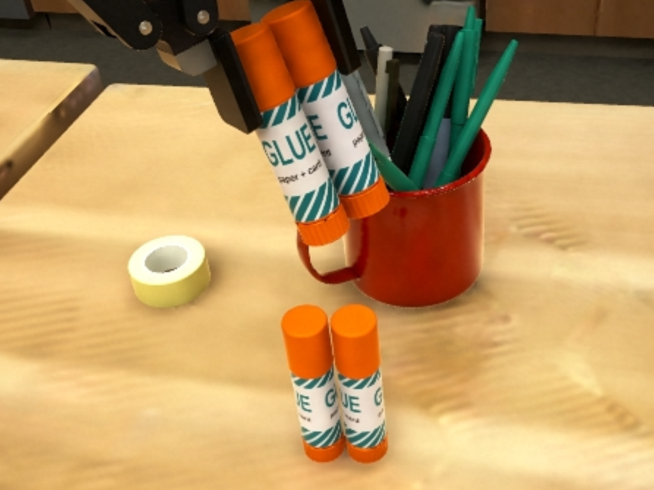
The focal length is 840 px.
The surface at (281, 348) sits 17.7 in from the camera.
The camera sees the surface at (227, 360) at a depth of 17.6 in.
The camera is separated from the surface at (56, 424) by 16.7 in.
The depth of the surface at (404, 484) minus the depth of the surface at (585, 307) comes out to -2.9 in.
